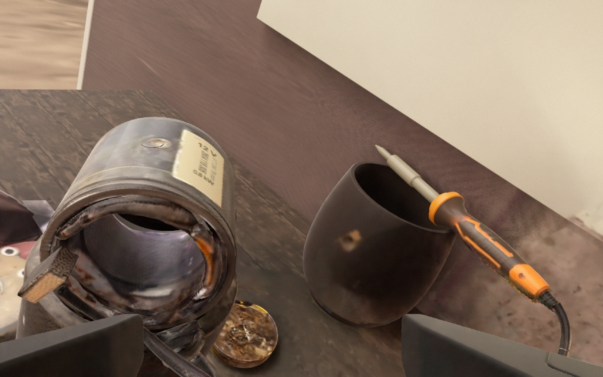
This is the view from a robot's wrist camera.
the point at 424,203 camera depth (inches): 20.6
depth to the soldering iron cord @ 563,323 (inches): 13.0
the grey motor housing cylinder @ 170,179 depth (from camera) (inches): 7.1
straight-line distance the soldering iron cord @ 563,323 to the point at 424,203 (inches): 8.6
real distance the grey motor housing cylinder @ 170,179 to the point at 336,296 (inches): 12.3
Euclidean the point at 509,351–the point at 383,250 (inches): 14.4
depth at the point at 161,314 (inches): 8.5
